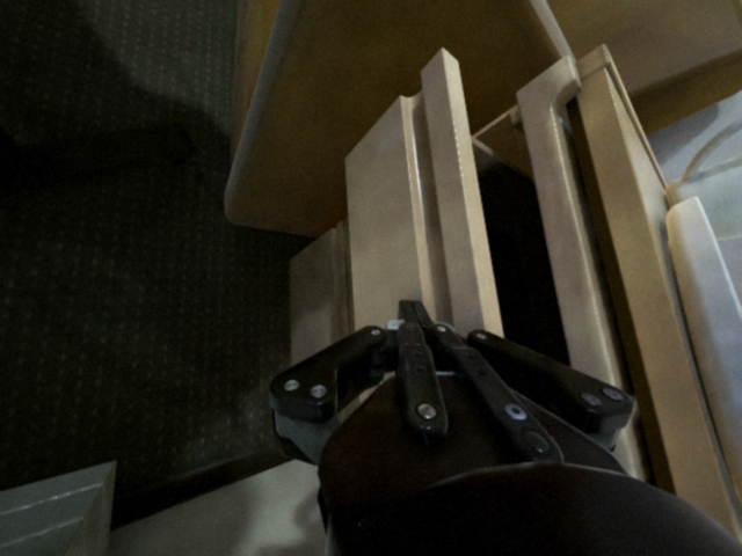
- forward gap from the gripper tips along the approach axis to the point at (569, 148): 8 centimeters
- fingers to the point at (302, 535) forward along the approach axis: 7 centimeters
- fingertip distance (the point at (358, 114)): 28 centimeters
- lateral correction for the point at (569, 148): right
- the point at (302, 535) lateral offset from jaws: 13 centimeters left
- wrist cam up-down from the gripper axis to the point at (302, 535): 40 centimeters down
